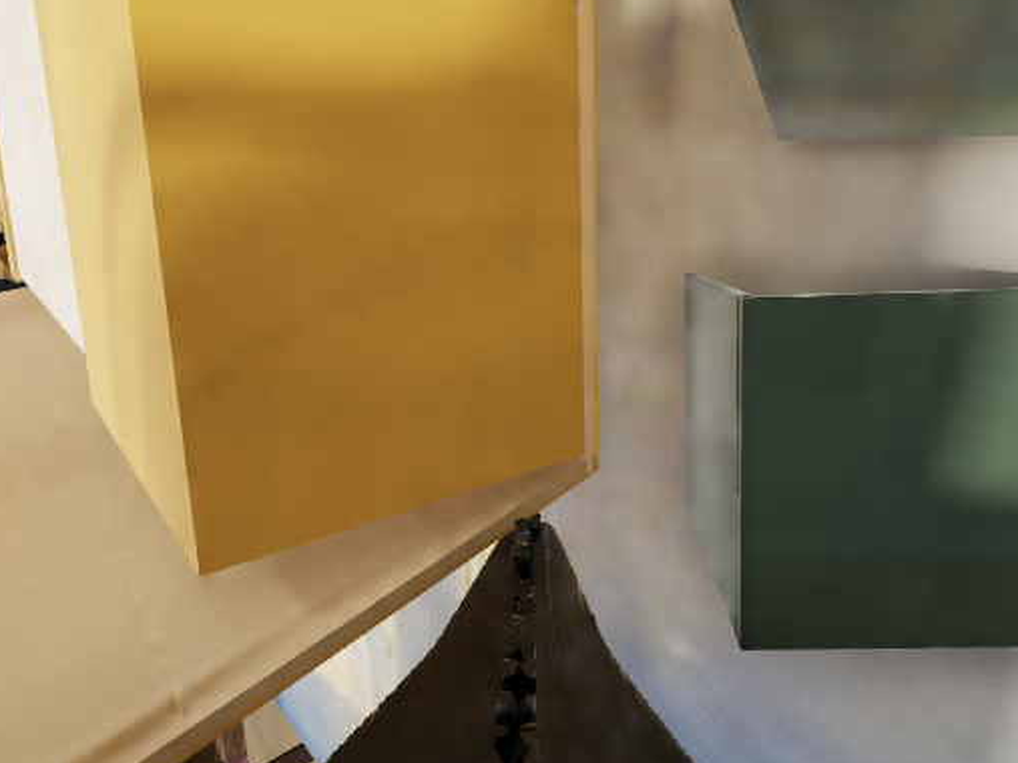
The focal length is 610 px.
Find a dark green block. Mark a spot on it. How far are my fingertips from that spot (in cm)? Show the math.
Where the fingertips would meet: at (530, 550), depth: about 9.5 cm
Dark green block: at (840, 464), depth: about 7.4 cm
Forward = object depth - fingertip depth = 7.4 - 9.5 = -2.1 cm
Right of the fingertips: about 3.9 cm
Down from the fingertips: about -1.8 cm
Distance = sqrt(forward^2 + right^2 + down^2) = sqrt((-2.1)^2 + 3.9^2 + (-1.8)^2) = 4.8 cm
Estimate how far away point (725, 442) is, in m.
0.08
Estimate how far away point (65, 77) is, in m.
0.09
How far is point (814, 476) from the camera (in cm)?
7.4
